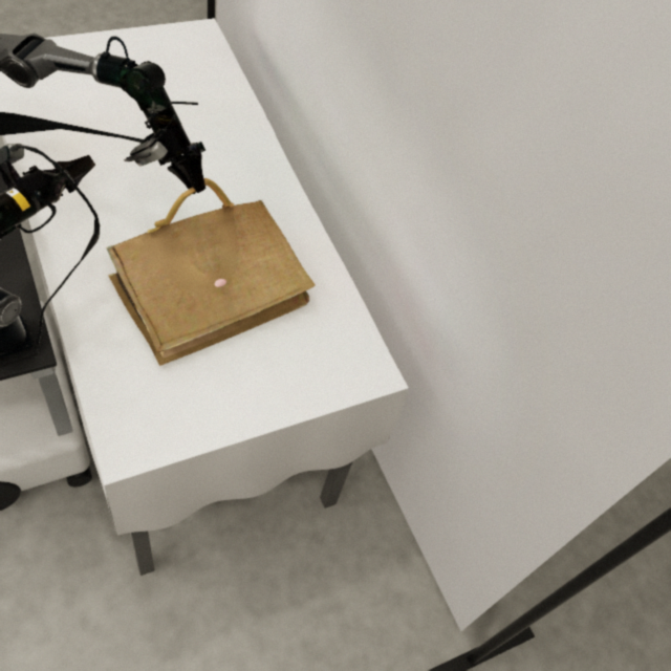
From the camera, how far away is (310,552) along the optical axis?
2146 millimetres

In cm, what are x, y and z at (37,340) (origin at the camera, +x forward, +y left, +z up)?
(144.1, 57.9, -0.9)

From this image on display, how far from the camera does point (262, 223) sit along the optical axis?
67.35 inches

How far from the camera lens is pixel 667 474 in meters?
2.470

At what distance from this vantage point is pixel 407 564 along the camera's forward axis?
2167 mm

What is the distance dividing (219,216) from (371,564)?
111.2 cm

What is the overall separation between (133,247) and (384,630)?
1.241 meters

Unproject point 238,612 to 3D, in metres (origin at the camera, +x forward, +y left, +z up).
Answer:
(2.022, 0.264, -0.755)

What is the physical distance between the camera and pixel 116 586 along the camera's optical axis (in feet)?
6.608

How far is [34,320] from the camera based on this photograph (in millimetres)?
1496

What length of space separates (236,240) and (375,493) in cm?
98.9

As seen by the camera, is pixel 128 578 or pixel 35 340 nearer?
pixel 35 340

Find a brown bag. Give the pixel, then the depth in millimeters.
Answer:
[187,259], 1614 millimeters

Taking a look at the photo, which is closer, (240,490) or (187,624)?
(240,490)

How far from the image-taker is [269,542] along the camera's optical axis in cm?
214.4

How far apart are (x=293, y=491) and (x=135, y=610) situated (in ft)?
1.801

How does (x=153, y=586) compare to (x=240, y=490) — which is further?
(x=153, y=586)

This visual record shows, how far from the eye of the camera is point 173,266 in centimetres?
160.0
